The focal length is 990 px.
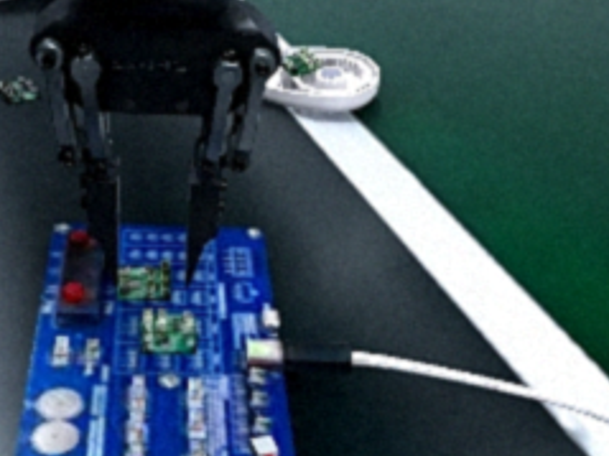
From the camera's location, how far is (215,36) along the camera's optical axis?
0.364 meters

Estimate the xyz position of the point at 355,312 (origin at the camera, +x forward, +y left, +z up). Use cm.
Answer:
(47.0, -2.4, -4.0)

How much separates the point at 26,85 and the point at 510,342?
34.7 cm

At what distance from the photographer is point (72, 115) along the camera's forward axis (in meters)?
0.393

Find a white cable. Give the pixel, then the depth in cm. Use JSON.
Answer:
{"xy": [342, 352], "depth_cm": 40.2}

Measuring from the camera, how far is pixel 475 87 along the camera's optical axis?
704 mm

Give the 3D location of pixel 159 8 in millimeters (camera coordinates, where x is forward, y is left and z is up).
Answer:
(346, 51, 76)

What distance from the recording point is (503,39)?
2.583 feet

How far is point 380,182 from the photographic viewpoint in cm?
57.6

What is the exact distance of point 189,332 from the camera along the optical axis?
1.344ft

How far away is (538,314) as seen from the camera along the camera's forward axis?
0.484m

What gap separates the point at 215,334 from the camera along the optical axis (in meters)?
0.417
